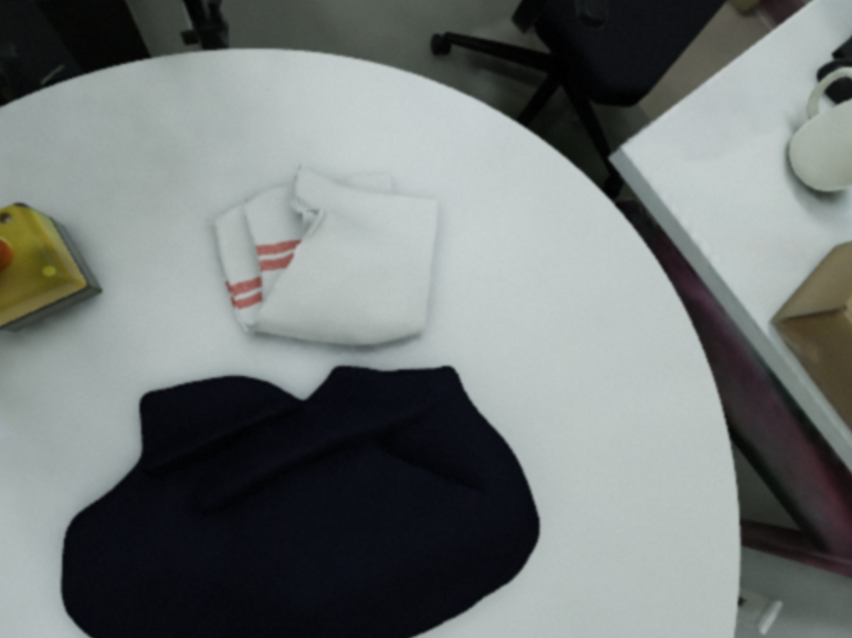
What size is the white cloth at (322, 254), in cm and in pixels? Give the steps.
Physical span ~ 19.9 cm
Opposite edges: (213, 242), (429, 267)
Apparent span = sqrt((429 - 213)**2 + (267 - 242)**2) = 217 px
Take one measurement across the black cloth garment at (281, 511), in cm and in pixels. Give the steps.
Physical span ~ 34.9 cm
Opposite edges: (80, 511), (537, 511)
Apparent span = 537 - 80 = 457 px
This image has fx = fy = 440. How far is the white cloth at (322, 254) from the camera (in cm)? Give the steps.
Distance from the camera = focal length * physical span / apparent span = 440 * 19.9 / 217 = 40.4 cm
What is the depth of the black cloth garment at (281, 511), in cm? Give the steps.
Distance from the camera = focal length * physical span / apparent span = 440 * 34.9 / 457 = 33.6 cm
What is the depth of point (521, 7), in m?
0.88
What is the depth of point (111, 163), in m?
0.40
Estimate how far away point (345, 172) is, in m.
0.45
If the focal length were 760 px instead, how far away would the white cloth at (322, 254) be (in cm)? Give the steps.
Distance from the camera = focal length * physical span / apparent span = 760 * 19.9 / 217 = 69.7 cm
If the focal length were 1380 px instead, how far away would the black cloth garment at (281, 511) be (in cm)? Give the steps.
Distance from the camera = focal length * physical span / apparent span = 1380 * 34.9 / 457 = 105.4 cm
